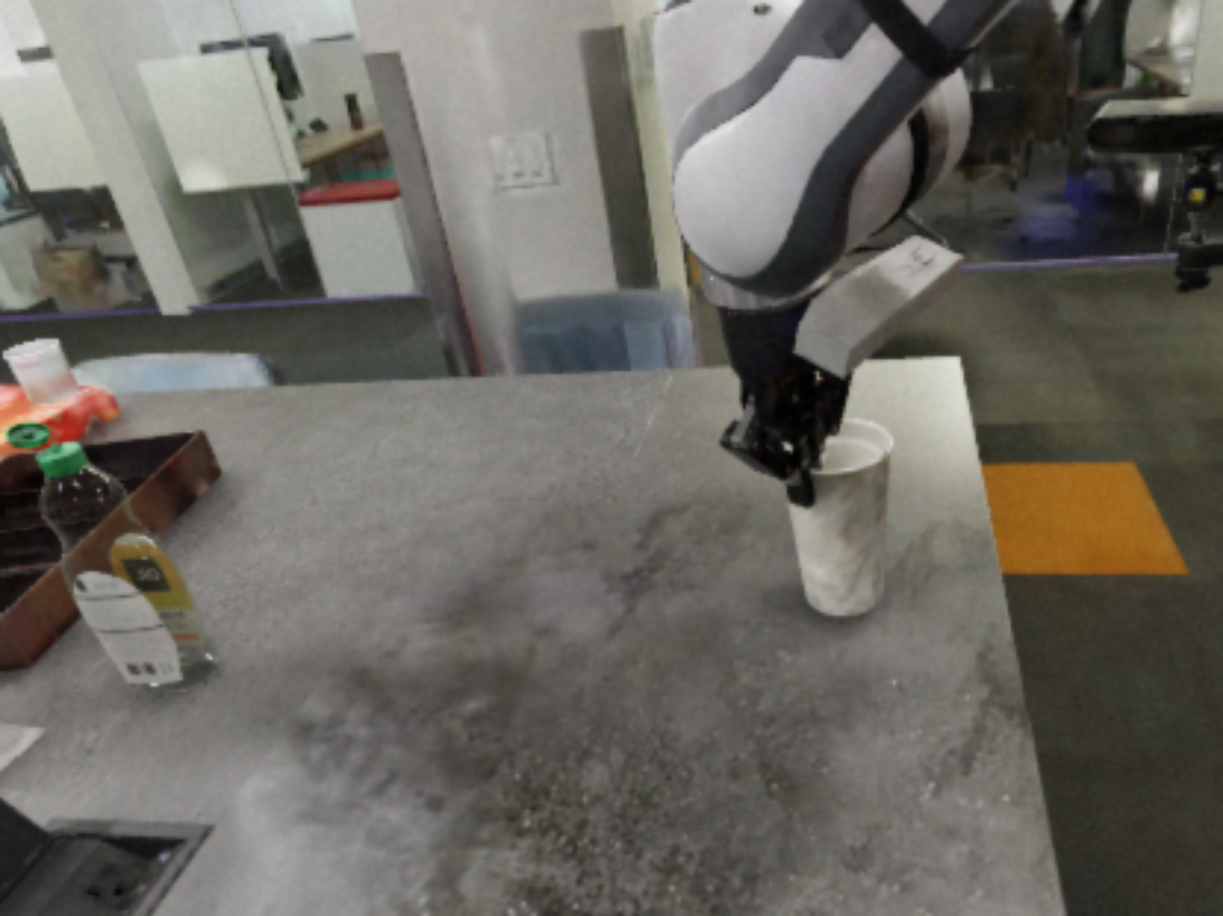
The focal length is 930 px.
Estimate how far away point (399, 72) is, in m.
2.144
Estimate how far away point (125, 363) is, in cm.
176.1
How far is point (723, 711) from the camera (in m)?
0.695
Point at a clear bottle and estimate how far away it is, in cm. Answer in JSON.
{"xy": [148, 640], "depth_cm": 74.9}
